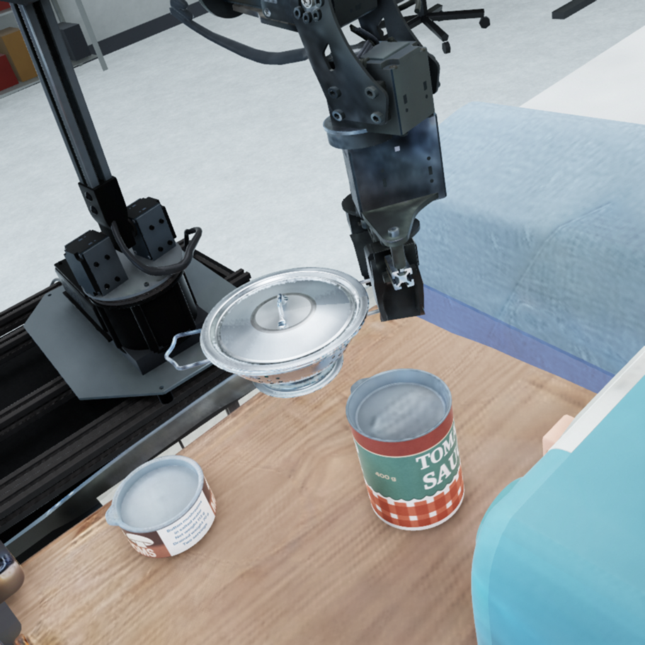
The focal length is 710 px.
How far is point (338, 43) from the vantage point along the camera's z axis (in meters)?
0.313

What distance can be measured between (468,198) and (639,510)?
17.11 inches

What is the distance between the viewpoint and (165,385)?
0.658 metres

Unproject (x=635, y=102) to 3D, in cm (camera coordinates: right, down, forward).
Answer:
(40.2, -28.2, 90.4)

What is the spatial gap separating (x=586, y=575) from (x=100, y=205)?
0.494 meters

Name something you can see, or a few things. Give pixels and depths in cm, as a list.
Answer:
- silver cookware (300, 332): 39.5 cm
- tomato sauce can (422, 485): 43.1 cm
- silver colander pot (311, 375): 39.3 cm

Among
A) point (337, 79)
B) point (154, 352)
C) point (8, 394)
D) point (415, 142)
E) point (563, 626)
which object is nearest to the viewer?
point (563, 626)

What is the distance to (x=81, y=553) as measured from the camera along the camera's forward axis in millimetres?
502

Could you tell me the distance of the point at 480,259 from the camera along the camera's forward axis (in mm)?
669

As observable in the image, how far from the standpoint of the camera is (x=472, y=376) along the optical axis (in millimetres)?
559

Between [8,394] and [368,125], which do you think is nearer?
[368,125]

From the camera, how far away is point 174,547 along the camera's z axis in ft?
1.568

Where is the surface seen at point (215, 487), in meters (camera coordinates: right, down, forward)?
(-0.079, 0.123, 0.525)

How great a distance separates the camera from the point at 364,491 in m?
0.491

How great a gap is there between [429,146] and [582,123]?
327 millimetres

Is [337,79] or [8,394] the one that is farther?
[8,394]

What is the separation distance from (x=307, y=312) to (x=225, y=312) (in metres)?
0.057

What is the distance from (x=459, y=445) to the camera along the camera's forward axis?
50.6 centimetres
